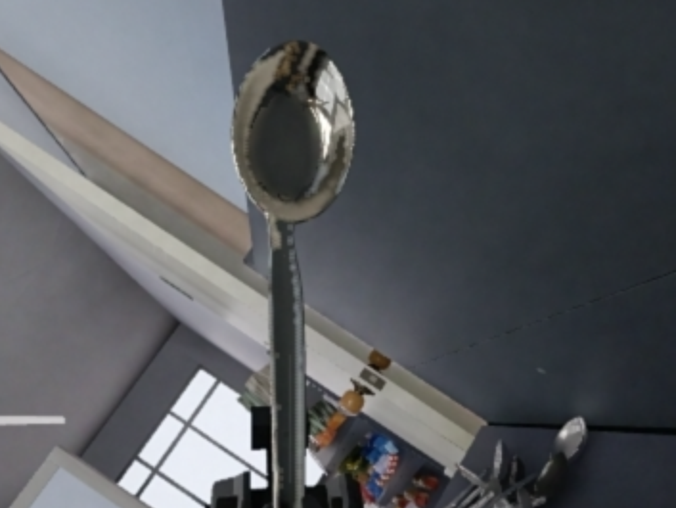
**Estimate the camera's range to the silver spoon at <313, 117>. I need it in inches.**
The silver spoon at <313, 117> sits about 6.9in away.

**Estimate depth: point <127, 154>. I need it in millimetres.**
It's roughly 1027mm from the lens.

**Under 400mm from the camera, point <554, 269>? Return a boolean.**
True

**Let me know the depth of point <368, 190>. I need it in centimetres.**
Roughly 37.3cm from the viewpoint.

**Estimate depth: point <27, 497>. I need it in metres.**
Around 1.416m.

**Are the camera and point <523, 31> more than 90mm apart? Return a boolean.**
True

